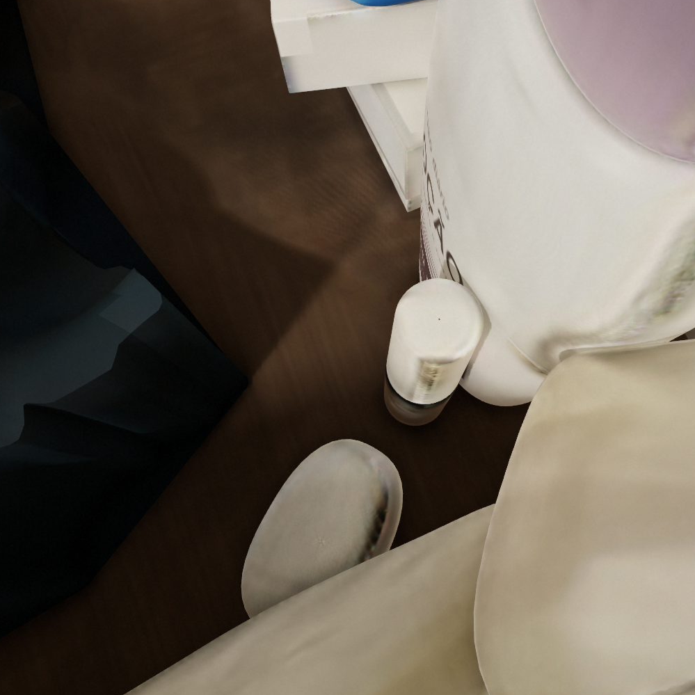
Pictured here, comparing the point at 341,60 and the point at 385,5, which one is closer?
the point at 385,5

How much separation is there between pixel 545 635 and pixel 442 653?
0.030 m

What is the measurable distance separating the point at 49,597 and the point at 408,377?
0.396 feet

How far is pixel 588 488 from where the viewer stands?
88 millimetres

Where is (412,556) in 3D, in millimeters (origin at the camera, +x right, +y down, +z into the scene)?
(13, 43, 144)

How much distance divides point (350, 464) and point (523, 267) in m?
0.088

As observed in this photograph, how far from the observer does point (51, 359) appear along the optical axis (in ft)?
0.454

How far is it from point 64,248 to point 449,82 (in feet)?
0.314

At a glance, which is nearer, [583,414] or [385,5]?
[583,414]

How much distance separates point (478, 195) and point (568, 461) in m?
0.042

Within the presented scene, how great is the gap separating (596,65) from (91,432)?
13.9 cm

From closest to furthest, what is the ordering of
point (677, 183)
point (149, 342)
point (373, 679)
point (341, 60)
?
point (677, 183), point (373, 679), point (149, 342), point (341, 60)

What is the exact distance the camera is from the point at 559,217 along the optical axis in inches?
3.54

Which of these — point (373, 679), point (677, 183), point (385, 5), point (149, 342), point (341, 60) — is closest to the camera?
point (677, 183)

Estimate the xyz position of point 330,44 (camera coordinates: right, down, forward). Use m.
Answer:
(-0.004, -0.080, 0.184)

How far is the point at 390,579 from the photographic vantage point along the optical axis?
13.8cm

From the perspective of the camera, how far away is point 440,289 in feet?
0.434

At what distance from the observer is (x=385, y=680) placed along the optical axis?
0.350 ft

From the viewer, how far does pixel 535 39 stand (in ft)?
0.275

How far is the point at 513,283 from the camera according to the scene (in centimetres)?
11.1

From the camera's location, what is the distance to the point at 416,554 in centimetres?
14.4

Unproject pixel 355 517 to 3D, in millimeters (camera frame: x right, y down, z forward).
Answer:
(2, 42, 175)

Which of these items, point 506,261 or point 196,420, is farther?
point 196,420
